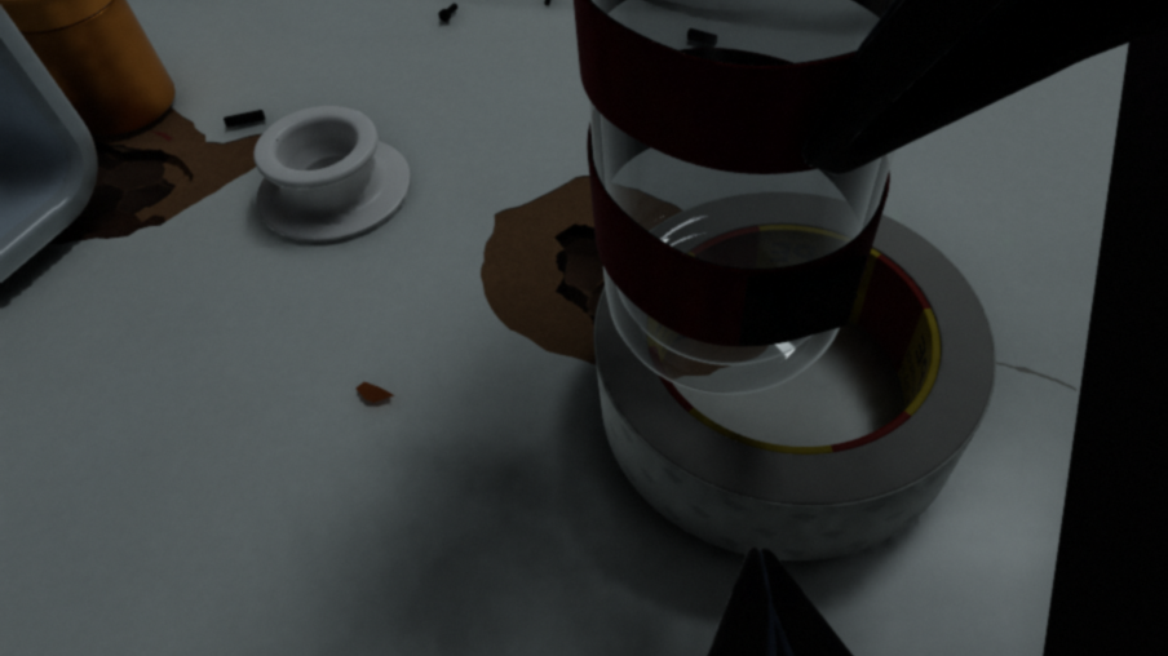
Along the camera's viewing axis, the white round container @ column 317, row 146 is 0.318 m out.
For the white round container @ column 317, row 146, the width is 0.054 m.
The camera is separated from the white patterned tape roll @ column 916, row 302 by 0.241 m.
